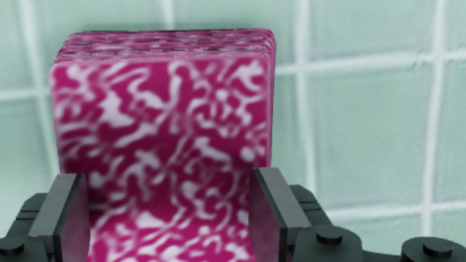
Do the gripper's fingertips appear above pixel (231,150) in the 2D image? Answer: no
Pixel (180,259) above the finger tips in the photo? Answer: no
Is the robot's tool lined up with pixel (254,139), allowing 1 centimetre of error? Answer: no
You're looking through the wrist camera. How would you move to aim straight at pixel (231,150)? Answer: 1.7 centimetres right, then 1.3 centimetres up
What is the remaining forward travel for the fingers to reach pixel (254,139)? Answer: 1.0 centimetres
